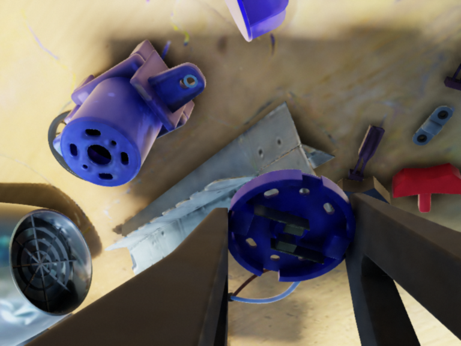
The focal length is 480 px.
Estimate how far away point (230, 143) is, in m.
0.207
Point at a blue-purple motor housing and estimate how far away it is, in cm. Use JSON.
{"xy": [143, 110], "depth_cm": 17.0}
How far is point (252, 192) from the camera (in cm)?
9.4
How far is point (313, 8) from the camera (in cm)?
16.7
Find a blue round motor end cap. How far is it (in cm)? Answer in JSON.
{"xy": [283, 211], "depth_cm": 10.0}
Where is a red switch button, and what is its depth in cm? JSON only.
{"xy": [428, 182], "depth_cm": 19.2}
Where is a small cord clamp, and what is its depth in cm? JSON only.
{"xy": [431, 127], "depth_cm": 18.2}
